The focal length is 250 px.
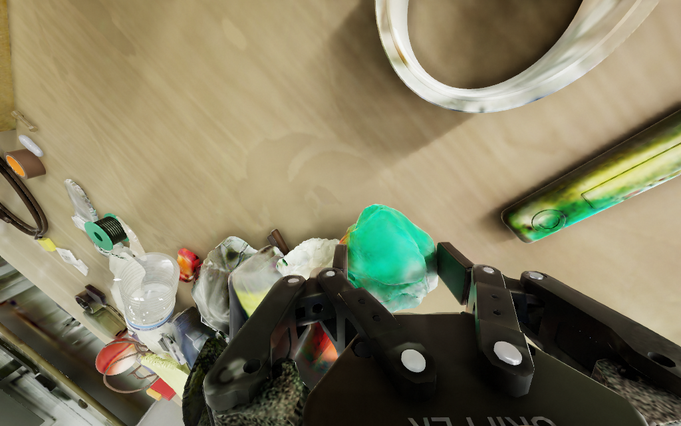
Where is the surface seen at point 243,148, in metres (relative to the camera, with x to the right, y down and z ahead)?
(-0.085, -0.056, 0.217)

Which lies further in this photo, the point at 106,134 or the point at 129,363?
the point at 129,363

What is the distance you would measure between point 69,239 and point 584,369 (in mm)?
701

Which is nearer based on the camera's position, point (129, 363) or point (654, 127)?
point (654, 127)

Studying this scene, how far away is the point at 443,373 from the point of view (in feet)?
0.23

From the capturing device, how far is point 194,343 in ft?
1.20

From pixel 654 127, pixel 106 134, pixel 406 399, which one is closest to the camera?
pixel 406 399

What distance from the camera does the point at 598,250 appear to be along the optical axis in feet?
0.51

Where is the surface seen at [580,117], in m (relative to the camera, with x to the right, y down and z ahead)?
(0.125, -0.050, 0.129)

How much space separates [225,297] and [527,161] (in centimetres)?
27.9

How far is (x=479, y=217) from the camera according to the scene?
172 millimetres

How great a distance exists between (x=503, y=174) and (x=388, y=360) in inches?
5.50

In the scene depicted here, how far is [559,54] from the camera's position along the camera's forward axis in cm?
10.4

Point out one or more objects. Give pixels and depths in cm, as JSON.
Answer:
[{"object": "whitish tape roll", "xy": [593, 29], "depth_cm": 9.0}, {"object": "brown tape roll", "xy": [28, 164], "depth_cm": 34.7}, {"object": "small plastic bag", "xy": [83, 208], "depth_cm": 36.5}, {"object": "plastic water bottle", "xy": [152, 270], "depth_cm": 30.0}]

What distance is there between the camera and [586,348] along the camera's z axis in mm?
87

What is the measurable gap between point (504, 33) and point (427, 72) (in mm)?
38

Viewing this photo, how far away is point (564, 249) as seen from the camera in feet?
0.53

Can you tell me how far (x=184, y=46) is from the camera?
0.19 m
